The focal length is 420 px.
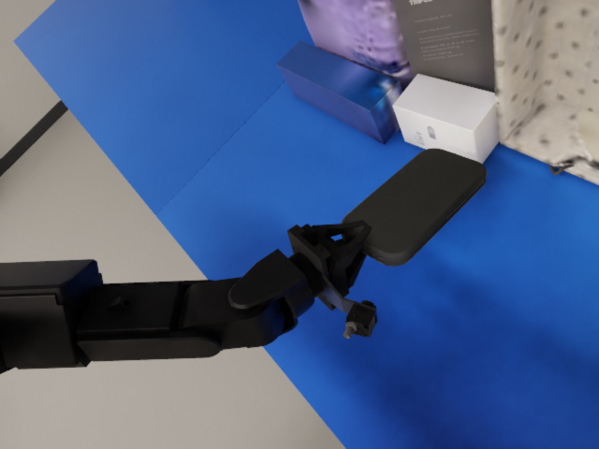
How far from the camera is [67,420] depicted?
5.679 ft

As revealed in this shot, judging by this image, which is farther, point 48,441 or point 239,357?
point 48,441

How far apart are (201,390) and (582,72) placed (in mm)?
1466

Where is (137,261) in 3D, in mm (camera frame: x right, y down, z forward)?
(-776, 177, 2011)

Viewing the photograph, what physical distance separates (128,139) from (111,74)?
370mm

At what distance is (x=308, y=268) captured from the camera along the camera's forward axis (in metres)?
0.47

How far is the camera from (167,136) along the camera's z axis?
1034mm

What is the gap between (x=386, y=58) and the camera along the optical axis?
68.0 centimetres

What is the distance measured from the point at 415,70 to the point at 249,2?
71.6cm

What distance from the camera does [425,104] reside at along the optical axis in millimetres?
623

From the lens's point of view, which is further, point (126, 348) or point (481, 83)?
point (481, 83)

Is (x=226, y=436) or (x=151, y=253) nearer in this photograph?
(x=226, y=436)

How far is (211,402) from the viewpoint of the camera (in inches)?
58.78

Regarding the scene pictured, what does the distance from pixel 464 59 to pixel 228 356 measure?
128.9cm

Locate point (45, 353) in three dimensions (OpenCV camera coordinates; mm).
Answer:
(-270, 137, 448)

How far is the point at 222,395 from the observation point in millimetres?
1490

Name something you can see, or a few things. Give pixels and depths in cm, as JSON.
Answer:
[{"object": "dark grey case", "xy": [444, 192], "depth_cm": 53.8}, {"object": "white carton", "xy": [443, 118], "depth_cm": 59.8}, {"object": "blue box", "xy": [373, 100], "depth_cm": 67.4}]

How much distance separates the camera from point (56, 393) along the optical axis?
1.83m
